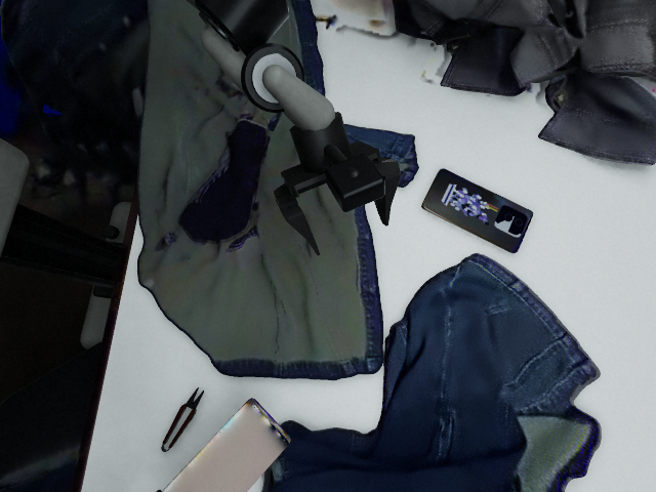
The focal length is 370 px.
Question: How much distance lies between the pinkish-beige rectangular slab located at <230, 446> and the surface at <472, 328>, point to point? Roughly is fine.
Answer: 35 centimetres.

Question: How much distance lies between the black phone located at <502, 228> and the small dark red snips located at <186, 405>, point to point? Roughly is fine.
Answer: 53 centimetres.

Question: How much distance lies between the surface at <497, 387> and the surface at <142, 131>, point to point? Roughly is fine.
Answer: 66 centimetres.

